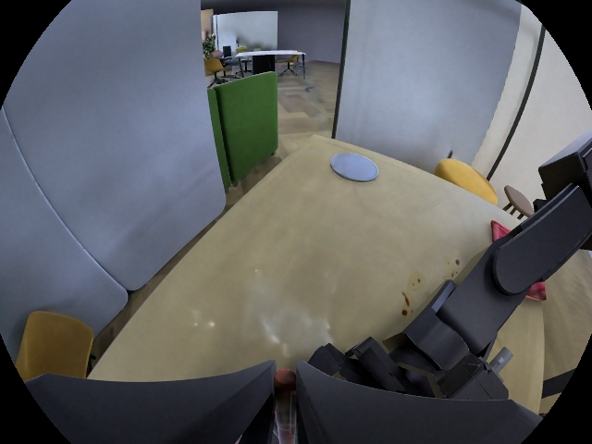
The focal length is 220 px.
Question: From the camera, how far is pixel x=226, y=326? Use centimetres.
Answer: 20.7 centimetres.

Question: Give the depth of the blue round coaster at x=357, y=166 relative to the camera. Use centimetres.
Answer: 41.0 centimetres.

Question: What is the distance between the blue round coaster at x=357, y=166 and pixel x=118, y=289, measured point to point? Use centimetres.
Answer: 118.4 centimetres.

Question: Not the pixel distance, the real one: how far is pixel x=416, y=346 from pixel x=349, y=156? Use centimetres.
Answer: 39.0 centimetres.

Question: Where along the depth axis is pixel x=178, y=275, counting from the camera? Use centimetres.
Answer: 24.4 centimetres.

